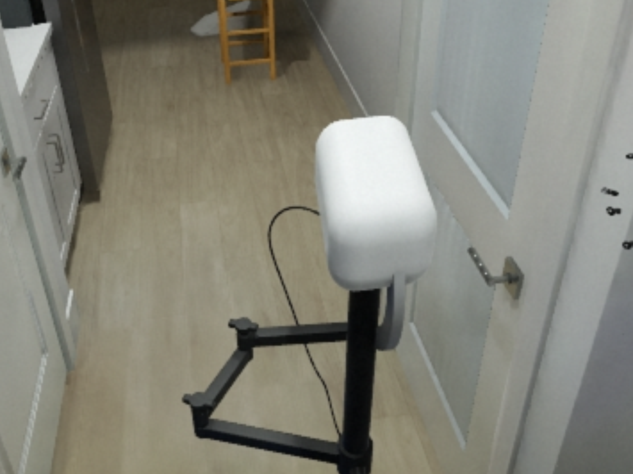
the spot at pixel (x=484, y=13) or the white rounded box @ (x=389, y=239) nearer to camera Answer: The white rounded box @ (x=389, y=239)
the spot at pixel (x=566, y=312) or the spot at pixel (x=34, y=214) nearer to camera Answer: The spot at pixel (x=566, y=312)
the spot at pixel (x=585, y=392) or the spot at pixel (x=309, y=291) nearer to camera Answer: The spot at pixel (x=585, y=392)
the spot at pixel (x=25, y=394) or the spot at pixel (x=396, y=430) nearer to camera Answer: The spot at pixel (x=25, y=394)
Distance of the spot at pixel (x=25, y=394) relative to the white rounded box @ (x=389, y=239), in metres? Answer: 1.67 m
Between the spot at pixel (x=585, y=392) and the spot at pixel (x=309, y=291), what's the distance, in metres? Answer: 1.61 m
